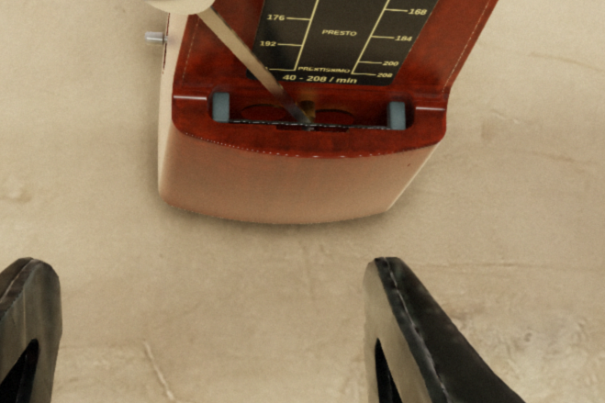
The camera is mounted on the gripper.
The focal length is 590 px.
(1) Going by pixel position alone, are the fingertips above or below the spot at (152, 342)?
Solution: The fingertips appear above the spot at (152, 342) in the picture.
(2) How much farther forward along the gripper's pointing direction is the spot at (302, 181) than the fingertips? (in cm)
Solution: Around 6.8cm forward.
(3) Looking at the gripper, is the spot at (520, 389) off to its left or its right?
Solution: The answer is right.
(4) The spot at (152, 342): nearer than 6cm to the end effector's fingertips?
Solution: no
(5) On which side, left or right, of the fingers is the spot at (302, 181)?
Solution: Right, that's it.
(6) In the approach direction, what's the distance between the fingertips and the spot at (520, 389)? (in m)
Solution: Estimated 0.045m.
